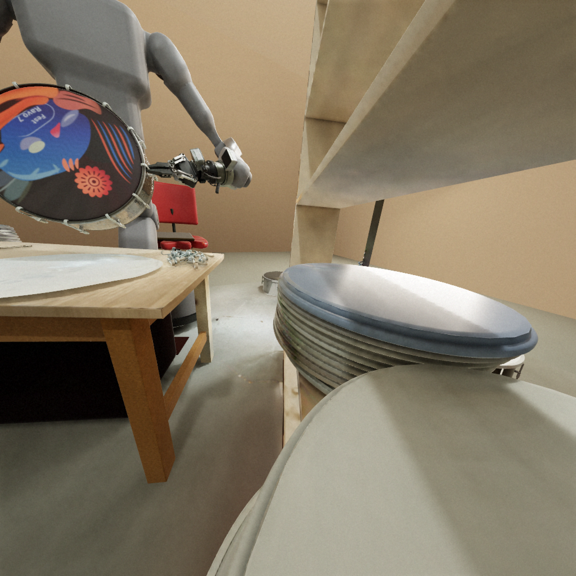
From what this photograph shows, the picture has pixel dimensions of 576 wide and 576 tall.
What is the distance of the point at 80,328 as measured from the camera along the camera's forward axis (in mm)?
304

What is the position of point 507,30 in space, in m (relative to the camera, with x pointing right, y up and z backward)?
(0.067, 0.079, -0.058)

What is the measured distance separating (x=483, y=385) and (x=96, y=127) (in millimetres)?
848

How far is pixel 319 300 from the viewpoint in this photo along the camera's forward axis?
0.658 ft

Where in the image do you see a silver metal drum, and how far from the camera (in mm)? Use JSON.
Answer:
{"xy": [75, 162], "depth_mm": 454}

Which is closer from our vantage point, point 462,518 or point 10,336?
point 462,518

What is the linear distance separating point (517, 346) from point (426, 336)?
0.08m

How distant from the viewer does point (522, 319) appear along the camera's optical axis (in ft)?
0.67

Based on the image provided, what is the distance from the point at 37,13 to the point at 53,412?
1.12m

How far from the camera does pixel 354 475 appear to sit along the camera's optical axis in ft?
0.28

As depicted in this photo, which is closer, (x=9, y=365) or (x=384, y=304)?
(x=384, y=304)

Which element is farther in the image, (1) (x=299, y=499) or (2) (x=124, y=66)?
(2) (x=124, y=66)

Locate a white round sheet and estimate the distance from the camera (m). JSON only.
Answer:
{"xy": [22, 278], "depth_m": 0.338}

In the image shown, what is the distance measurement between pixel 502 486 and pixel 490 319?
0.17m

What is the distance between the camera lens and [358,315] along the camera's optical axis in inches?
6.93

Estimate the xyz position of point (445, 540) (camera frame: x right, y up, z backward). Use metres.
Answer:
(0.059, -0.095, -0.071)

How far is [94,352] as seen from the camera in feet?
1.54

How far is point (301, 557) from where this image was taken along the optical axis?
0.06 metres

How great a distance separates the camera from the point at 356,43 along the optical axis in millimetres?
367
